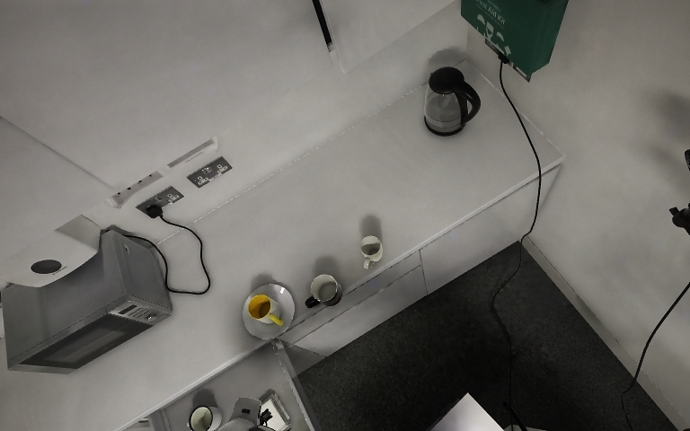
What's the camera's distance to the clear glass kettle at (443, 117)?
Answer: 4.9 ft
Estimate the true distance between the wall socket at (167, 197) and the white mug at (203, 418).
Answer: 2.7 ft
What's the camera depth reading for the wall socket at (167, 197)?
Answer: 4.9 ft
